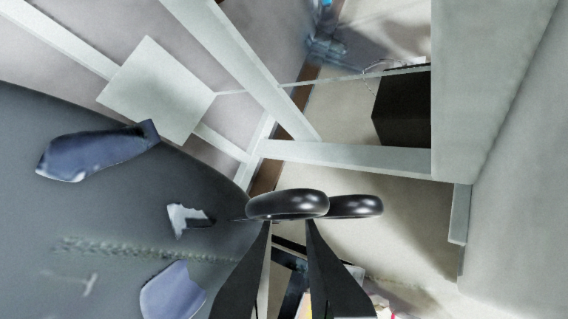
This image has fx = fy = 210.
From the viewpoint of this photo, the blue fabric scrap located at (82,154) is 150 mm away.
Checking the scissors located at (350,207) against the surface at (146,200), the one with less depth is the scissors located at (350,207).
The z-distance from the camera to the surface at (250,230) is 305 mm.
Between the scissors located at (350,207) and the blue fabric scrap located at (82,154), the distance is 187 mm.
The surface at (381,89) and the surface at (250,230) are 478 mm apart.
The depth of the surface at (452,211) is 451 mm.
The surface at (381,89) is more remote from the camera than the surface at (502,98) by 324 mm.
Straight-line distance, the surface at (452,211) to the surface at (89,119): 613 mm.
